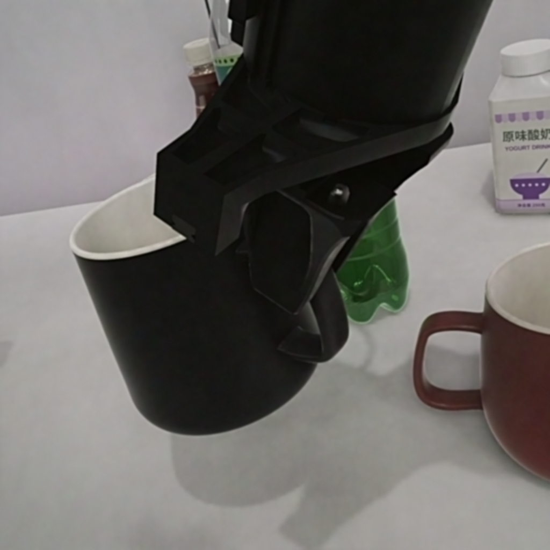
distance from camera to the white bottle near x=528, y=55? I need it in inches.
I'd estimate 19.2 inches.

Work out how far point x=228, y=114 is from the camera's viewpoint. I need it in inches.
The depth is 6.6 inches.

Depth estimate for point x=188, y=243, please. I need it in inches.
9.8 inches, roughly.

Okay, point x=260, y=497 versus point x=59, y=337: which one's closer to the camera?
Point x=260, y=497, by the look of it.

